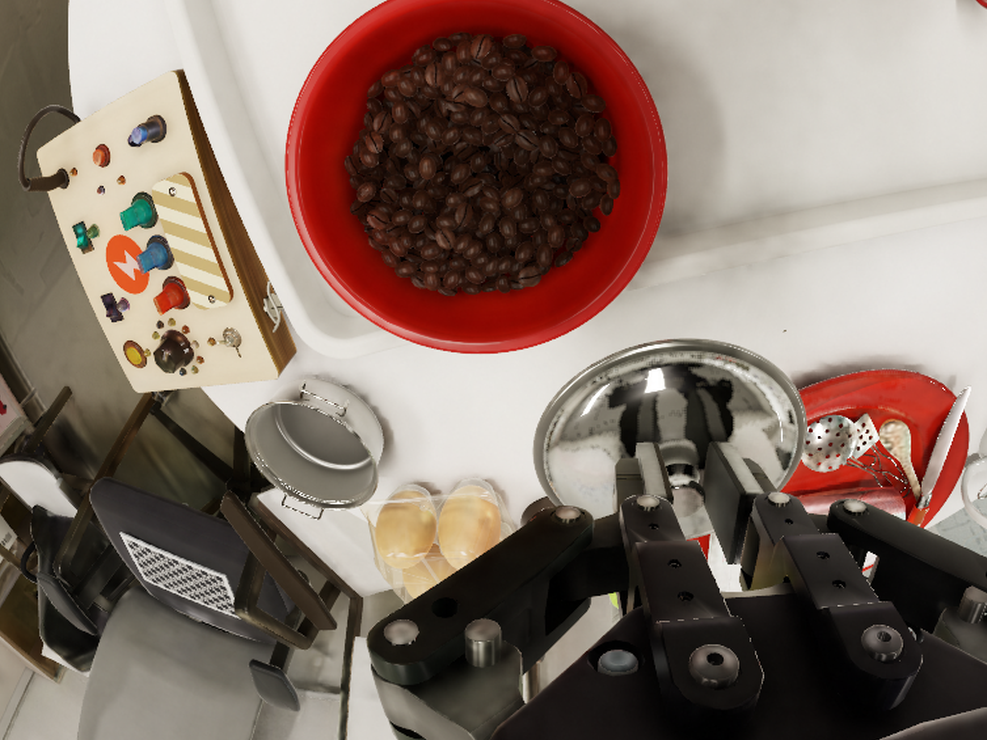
Should the jaws be shifted right to match up with the red bowl seen at (395, 309)? Return a boolean. Answer: false
Along the gripper's forward direction, how far do the fingertips have left to the red bowl seen at (395, 309)? Tell me briefly. Answer: 8.7 cm in the pointing direction.
